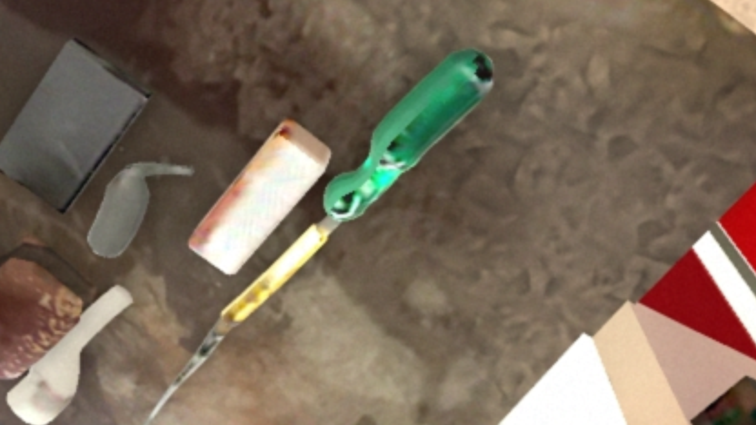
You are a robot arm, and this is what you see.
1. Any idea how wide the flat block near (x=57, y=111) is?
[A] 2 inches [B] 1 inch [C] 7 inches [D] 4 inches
A
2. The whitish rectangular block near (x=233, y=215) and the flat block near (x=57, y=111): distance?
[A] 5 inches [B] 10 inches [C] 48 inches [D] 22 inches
A
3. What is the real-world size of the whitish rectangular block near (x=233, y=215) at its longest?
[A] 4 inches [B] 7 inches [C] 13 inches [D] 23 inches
A
